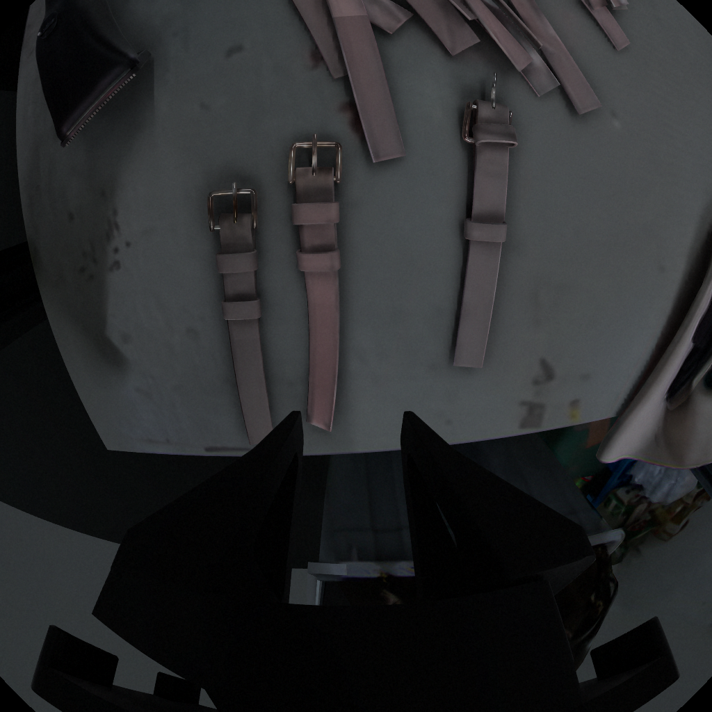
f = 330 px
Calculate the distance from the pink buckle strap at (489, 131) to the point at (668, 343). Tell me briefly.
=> Roughly 10 inches in a straight line.
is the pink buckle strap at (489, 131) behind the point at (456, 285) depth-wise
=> No.
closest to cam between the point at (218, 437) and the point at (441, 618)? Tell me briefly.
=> That's the point at (441, 618).
